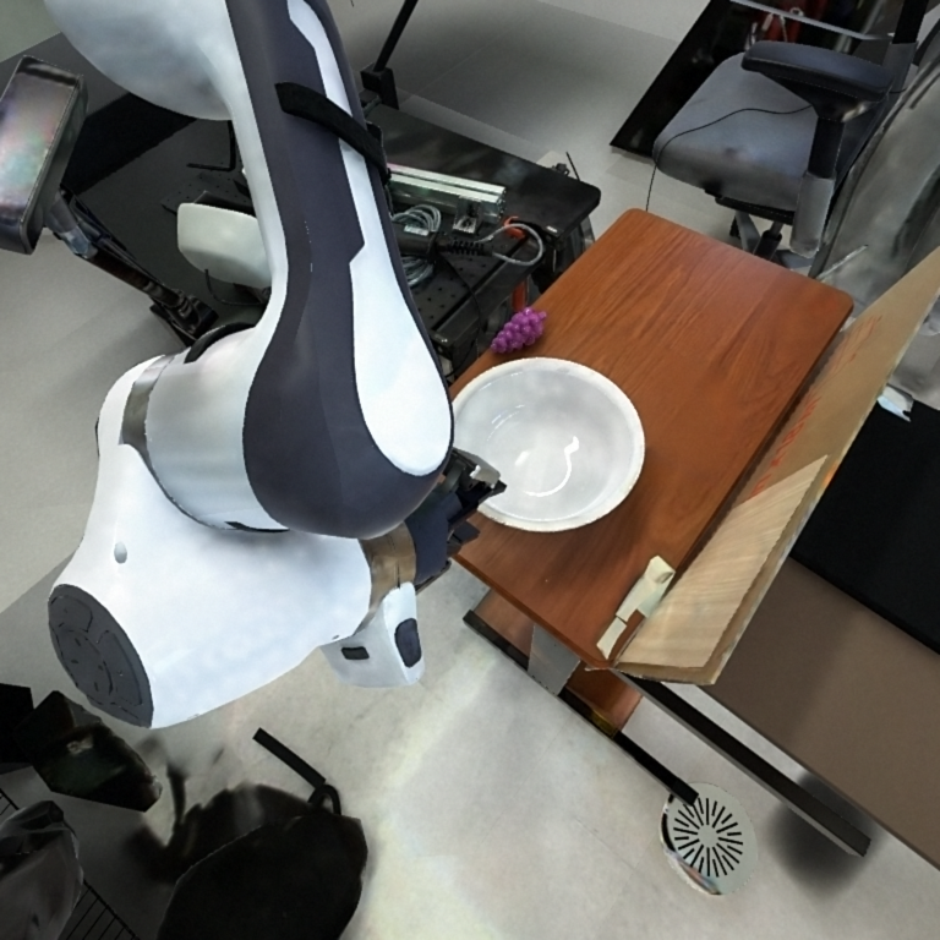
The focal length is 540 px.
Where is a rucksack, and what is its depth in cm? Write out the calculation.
Pixel: (216, 898)
Edges: (227, 844), (354, 911)
Span in pixels = √((354 - 227)² + (911 - 844)²) = 144 px
Real span ≈ 26.2 cm
Depth = focal length × real span / span in pixels = 540 × 26.2 / 144 = 98.2 cm
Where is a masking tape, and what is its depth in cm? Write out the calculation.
Pixel: (648, 600)
Edges: (604, 656), (666, 563)
Span in pixels = √((666 - 604)² + (656 - 563)²) = 112 px
Real span ≈ 11.6 cm
Depth = focal length × real span / span in pixels = 540 × 11.6 / 112 = 55.9 cm
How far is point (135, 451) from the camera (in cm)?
23.5
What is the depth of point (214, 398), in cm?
21.1
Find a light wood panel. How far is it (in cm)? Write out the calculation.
Pixel: (711, 585)
Edges: (658, 665), (809, 463)
Span in pixels = √((809 - 658)² + (665 - 463)²) = 252 px
Real span ≈ 21.9 cm
Depth = focal length × real span / span in pixels = 540 × 21.9 / 252 = 46.9 cm
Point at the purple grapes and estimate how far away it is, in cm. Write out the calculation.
Pixel: (518, 329)
Edges: (500, 352), (539, 313)
Span in pixels = √((539 - 500)² + (352 - 313)²) = 55 px
Real span ≈ 6.8 cm
Depth = focal length × real span / span in pixels = 540 × 6.8 / 55 = 66.8 cm
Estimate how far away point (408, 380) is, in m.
0.213
